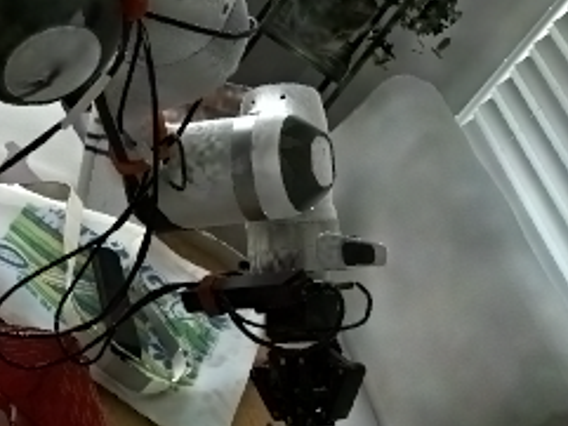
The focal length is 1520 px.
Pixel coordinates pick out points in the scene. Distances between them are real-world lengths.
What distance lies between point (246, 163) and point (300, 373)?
22.4cm

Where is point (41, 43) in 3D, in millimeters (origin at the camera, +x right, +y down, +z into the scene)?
(-155, -108, 970)

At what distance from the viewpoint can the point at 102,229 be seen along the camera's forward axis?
170.3 cm

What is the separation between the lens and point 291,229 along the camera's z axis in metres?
1.42

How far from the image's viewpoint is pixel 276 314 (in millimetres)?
1427

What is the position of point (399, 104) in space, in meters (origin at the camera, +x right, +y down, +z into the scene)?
(0.222, -0.209, 3.012)

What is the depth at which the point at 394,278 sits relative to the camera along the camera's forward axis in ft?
9.20

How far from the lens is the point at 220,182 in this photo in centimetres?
133.8

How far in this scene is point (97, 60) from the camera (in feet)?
3.31

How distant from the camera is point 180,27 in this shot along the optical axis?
1.06 meters

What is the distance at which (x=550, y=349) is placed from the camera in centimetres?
255.0

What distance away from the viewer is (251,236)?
56.70 inches

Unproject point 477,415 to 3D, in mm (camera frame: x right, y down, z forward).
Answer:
(321, 339, 2568)
